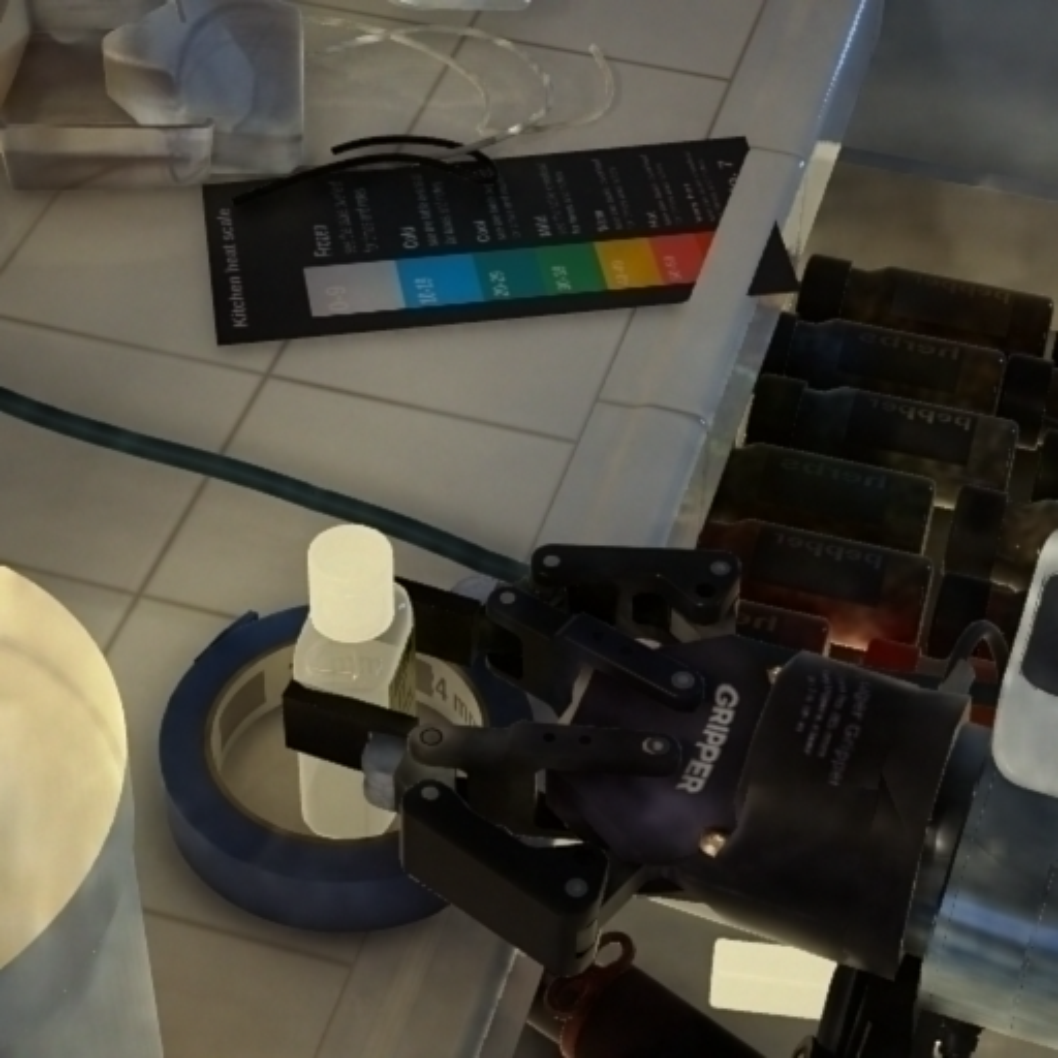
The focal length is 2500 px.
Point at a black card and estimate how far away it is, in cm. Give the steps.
Location: (430, 255)
Edge pixels: (208, 265), (720, 218)
Size in the image = √((720 - 208)² + (265 - 218)²) = 514 px
True size ≈ 18.9 cm
Depth = focal length · true size / size in the image = 2500 · 18.9 / 514 = 91.9 cm
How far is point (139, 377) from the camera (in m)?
0.859
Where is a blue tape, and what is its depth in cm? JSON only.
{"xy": [197, 790], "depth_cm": 69.6}
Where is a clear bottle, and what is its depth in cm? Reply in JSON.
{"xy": [387, 660], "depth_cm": 67.3}
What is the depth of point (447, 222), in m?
0.922
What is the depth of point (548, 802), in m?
0.664
